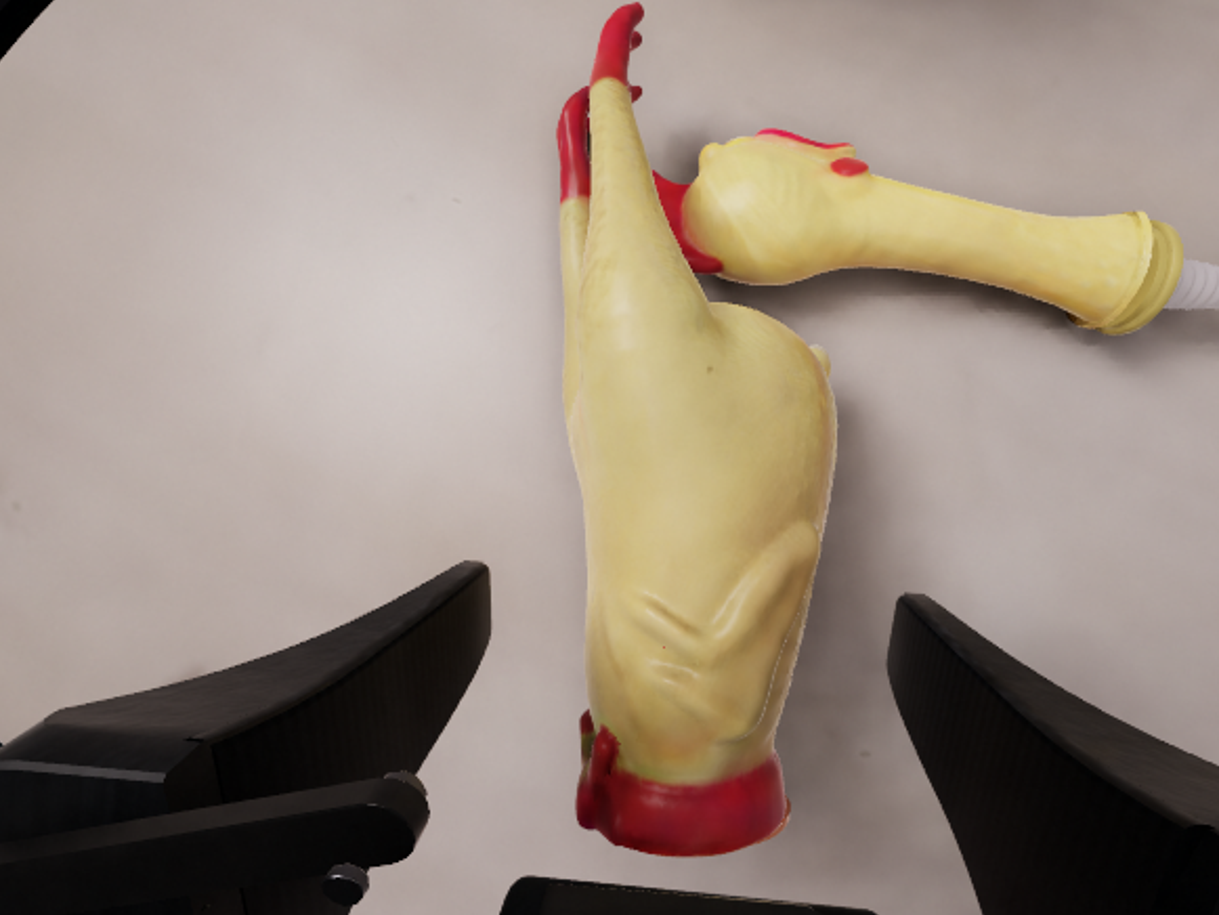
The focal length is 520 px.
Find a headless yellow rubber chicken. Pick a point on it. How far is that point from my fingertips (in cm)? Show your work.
Where the fingertips would meet: at (688, 618), depth: about 12.1 cm
Headless yellow rubber chicken: at (718, 622), depth: about 10.6 cm
Forward = object depth - fingertip depth = 10.6 - 12.1 = -1.5 cm
Right of the fingertips: about 0.6 cm
Down from the fingertips: about -0.4 cm
Distance = sqrt(forward^2 + right^2 + down^2) = sqrt((-1.5)^2 + 0.6^2 + (-0.4)^2) = 1.7 cm
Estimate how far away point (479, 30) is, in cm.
20.6
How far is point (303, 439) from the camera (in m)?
0.188
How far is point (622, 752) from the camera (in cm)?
11.3
